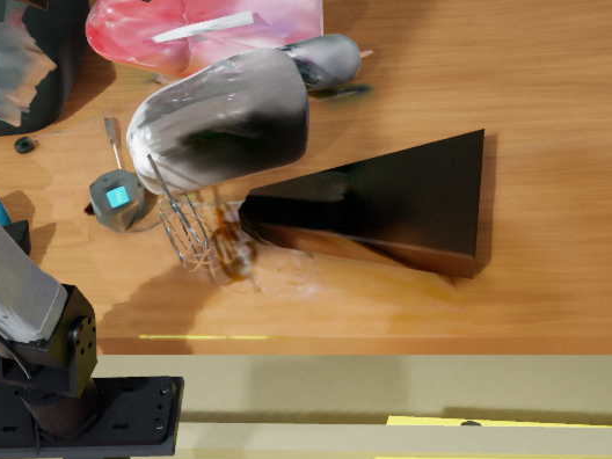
**Question:** Looking at this photo, what's the depth of the plastic wrapped package at <237, 113> in cm?
**Answer:** 87.5cm.

**Question:** Which of these two is further from the camera: the point at <342, 213>, the point at <89, 341>?
**Answer:** The point at <342, 213>.

**Question:** Say the depth of the point at <57, 0>. (in cm)
**Answer:** 108.8cm.

**Question:** Roughly how much farther back than the point at <30, 446> is the black box at <413, 223> in cm?
**Answer:** 11.7cm.

**Question:** Nearer to camera: the point at <143, 436>, or the point at <470, 213>?
**Answer:** The point at <143, 436>.

**Question:** How far away from the viewer does the point at <227, 139> sit in cm?
**Answer:** 87.6cm.

**Question:** Kindly provide the distance between the black box at <413, 223> and the point at <470, 213>. (in cm)
**Answer:** 6.4cm.

